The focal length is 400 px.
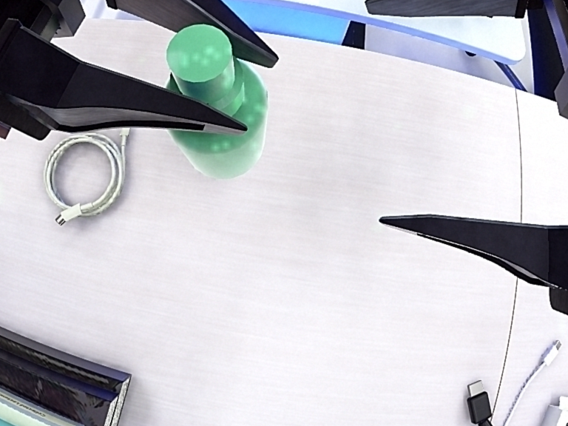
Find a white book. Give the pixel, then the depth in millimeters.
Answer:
(44, 422), 218 millimeters

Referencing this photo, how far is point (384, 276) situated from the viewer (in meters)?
0.326

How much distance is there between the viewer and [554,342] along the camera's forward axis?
1.092 feet

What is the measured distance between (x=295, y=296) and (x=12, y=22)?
27.9cm

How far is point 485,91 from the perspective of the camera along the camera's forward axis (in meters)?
0.364

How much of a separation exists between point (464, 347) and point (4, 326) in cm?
41.4

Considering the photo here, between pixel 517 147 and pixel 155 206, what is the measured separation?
354mm

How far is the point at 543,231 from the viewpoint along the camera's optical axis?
105 mm

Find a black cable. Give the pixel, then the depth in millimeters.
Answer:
(484,410), 304 millimeters

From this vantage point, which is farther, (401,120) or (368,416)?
(401,120)

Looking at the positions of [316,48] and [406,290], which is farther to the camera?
[316,48]

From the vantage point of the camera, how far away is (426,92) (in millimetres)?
356

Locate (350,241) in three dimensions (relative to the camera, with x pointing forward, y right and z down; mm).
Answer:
(328, 55, 24)

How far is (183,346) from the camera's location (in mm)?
303

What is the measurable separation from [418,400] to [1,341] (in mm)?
360

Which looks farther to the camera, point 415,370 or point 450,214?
point 450,214

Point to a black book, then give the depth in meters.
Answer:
[24,345], 0.265 meters

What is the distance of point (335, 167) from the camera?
13.23 inches

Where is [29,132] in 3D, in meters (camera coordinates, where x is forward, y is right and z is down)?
(0.119, -0.090, -0.028)

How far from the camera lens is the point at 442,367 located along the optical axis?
320 mm
